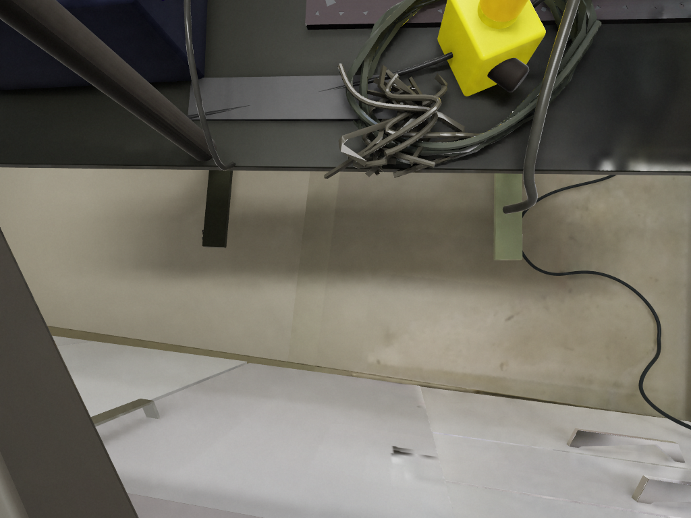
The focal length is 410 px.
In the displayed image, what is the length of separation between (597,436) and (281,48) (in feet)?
2.413

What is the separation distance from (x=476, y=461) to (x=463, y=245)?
69.1cm

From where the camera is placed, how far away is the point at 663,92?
1.318 feet

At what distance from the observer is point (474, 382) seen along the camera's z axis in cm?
112.1

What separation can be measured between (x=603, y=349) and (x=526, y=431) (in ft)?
1.649

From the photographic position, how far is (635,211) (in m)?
1.117

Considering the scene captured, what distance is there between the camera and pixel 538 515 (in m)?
0.427

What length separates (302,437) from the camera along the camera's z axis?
0.582m

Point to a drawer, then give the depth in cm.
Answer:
[515,427], 76.1 cm

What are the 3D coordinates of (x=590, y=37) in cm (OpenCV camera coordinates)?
(22.6, -20.5, 38.4)

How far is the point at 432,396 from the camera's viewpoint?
95.3 cm

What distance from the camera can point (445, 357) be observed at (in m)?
1.138

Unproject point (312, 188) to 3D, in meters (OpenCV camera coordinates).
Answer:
(-0.099, -0.210, 1.235)

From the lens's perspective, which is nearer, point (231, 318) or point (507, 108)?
point (507, 108)

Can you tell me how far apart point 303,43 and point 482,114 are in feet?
0.670

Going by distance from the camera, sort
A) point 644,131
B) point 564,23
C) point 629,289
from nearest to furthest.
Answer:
point 564,23
point 644,131
point 629,289

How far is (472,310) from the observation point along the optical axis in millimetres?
1142

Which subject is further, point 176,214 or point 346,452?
point 176,214

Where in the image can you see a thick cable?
(554, 65)
